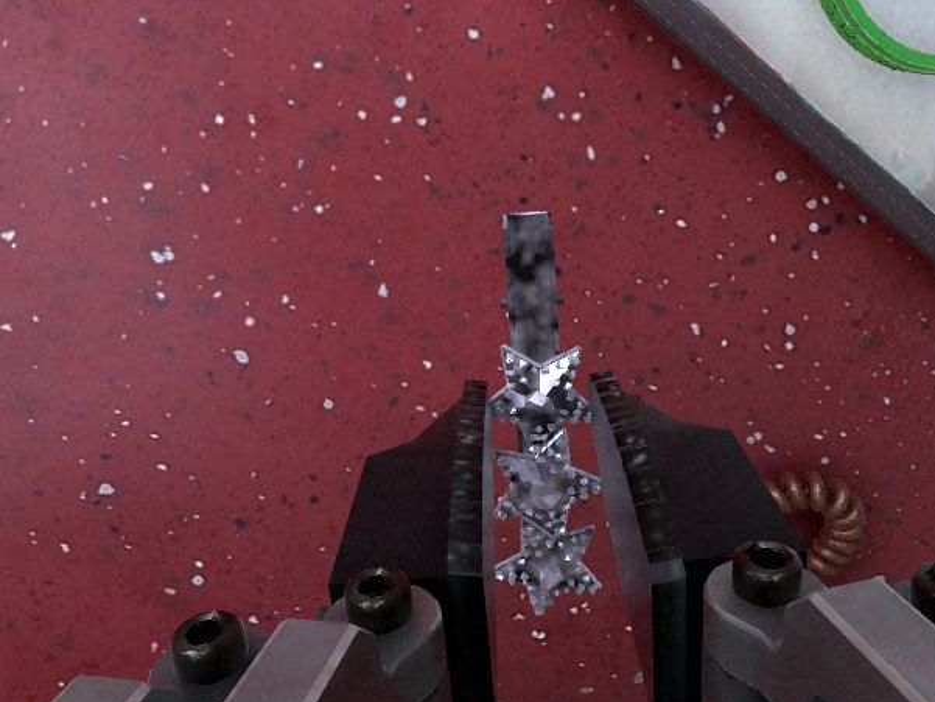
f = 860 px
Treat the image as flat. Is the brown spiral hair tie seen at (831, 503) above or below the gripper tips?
The brown spiral hair tie seen at (831, 503) appears below the gripper tips in the image.
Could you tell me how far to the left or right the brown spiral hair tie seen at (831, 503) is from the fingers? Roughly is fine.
Roughly 10 cm to the right for the brown spiral hair tie seen at (831, 503).
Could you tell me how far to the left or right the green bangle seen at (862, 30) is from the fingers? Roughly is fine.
Roughly 9 cm to the right for the green bangle seen at (862, 30).
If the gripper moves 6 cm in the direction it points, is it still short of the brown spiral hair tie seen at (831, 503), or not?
Yes
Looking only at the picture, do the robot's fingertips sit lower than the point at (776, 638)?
No.
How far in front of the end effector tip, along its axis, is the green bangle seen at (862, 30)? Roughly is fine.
Around 11 cm to go.
